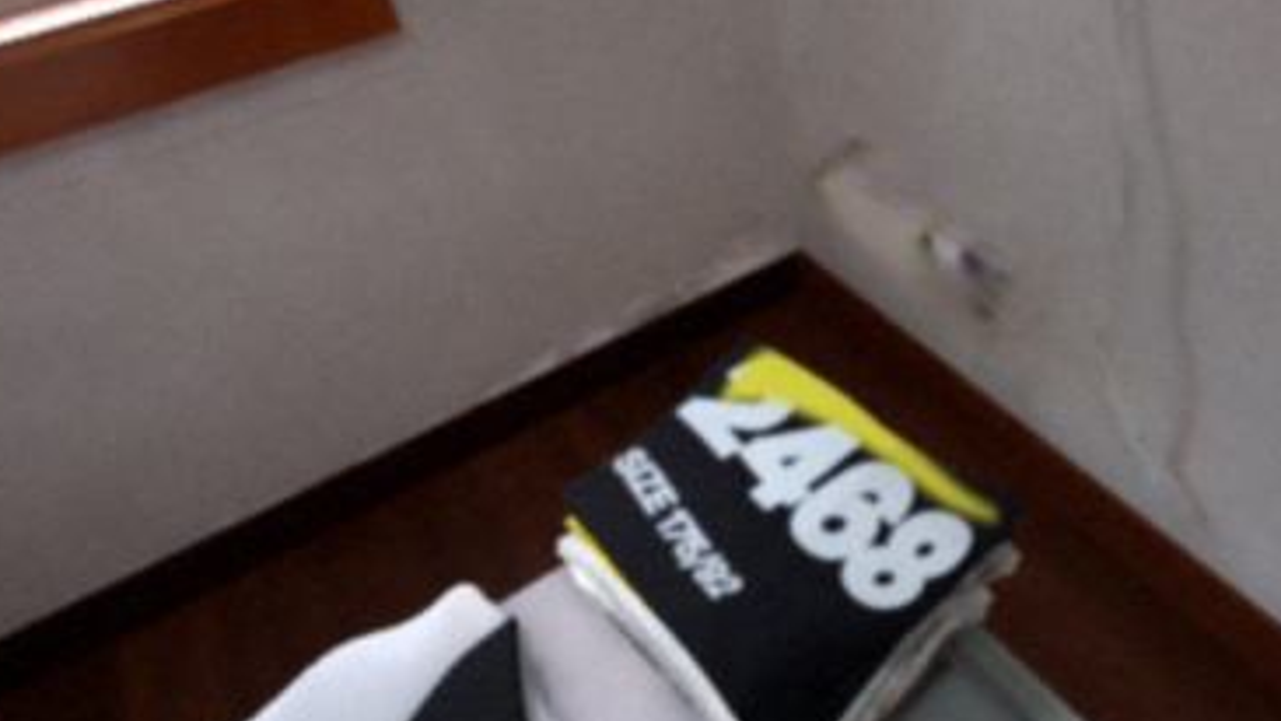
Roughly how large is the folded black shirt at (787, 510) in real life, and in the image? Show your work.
Real span ≈ 13.4 cm
Endpoints: (674, 636), (873, 416)
Apparent span = √((873 - 674)² + (636 - 416)²) = 297 px
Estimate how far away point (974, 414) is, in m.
1.37
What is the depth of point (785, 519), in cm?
38.1
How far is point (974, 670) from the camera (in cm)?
37.6
